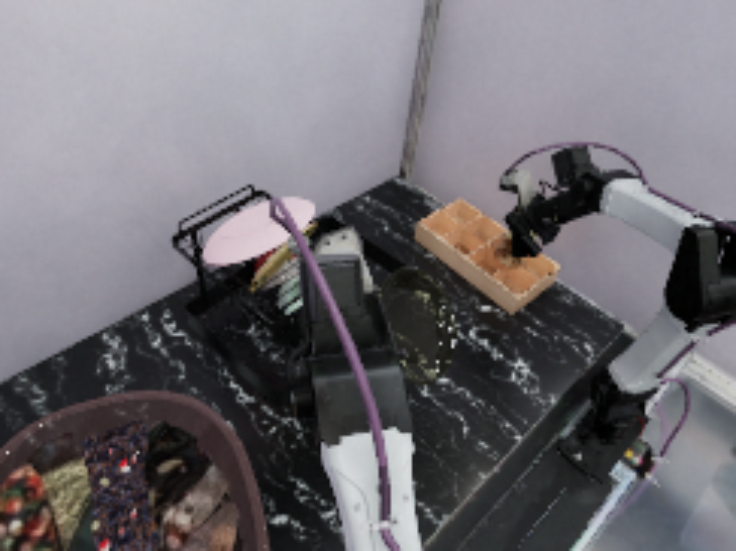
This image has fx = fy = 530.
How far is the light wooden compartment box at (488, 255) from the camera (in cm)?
129.7
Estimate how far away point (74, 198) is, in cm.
87.7
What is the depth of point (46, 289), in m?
0.936
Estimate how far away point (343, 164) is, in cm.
134.7
